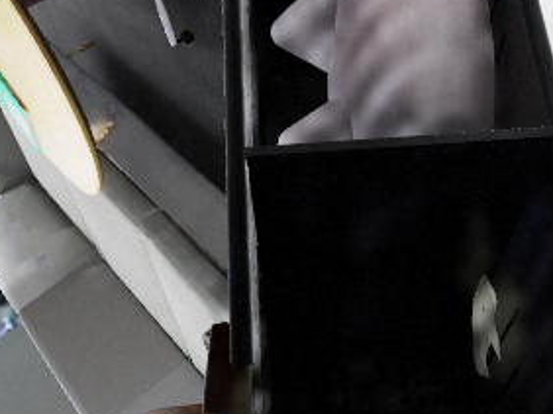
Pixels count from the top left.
range delta the spot at pixel column 320, row 42 minus the spot at pixel column 530, row 87:
5.2 centimetres
est. distance the spot at pixel column 320, row 42 to the spot at pixel column 410, row 387:
9.3 centimetres
the spot at pixel column 440, row 34/the spot at pixel column 410, row 387 farther from lens:
the spot at pixel column 410, row 387
measured depth of the spot at pixel column 530, row 271:
18.0 centimetres
